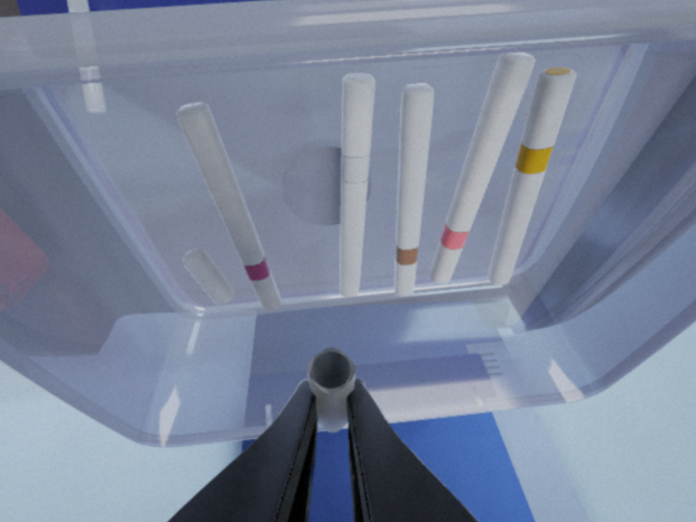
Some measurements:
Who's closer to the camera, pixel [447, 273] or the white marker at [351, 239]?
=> the white marker at [351, 239]
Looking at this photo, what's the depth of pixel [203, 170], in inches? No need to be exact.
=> 5 inches
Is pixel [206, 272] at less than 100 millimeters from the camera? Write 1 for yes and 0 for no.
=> 0
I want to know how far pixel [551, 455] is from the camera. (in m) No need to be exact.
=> 0.25 meters
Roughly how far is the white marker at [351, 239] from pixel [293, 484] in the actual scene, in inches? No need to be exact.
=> 5 inches
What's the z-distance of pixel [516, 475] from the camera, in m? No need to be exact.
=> 0.24 meters
